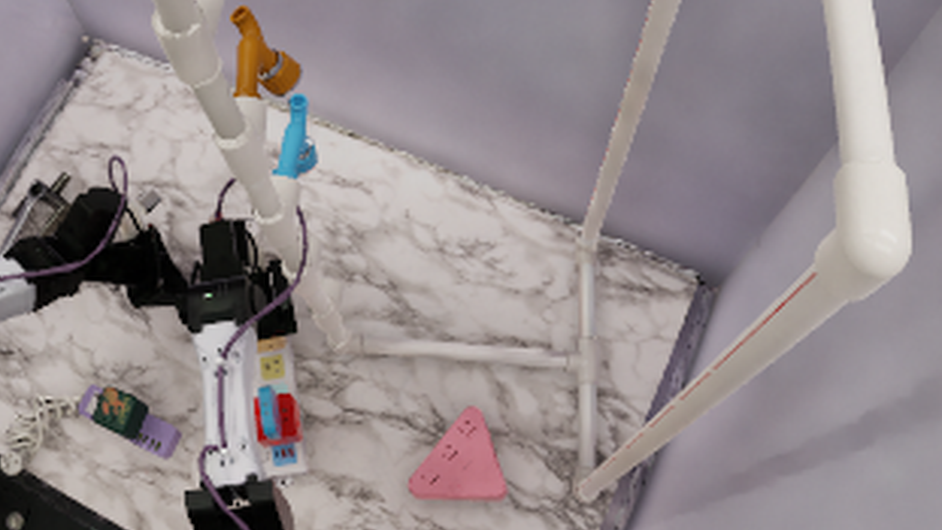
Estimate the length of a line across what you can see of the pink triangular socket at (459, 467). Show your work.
Actual size ~ 12.3 cm
Edges: (458, 499), (462, 412)
Size in the image = sqrt((462 - 458)**2 + (499 - 412)**2) = 87 px
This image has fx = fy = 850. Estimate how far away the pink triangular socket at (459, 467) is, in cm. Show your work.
Distance = focal length * actual size / size in the image = 850 * 12.3 / 87 = 120.2 cm
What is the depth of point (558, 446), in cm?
121.1
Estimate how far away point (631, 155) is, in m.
1.073
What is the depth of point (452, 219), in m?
1.300
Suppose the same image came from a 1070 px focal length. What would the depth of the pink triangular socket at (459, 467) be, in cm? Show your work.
Distance = focal length * actual size / size in the image = 1070 * 12.3 / 87 = 151.3 cm
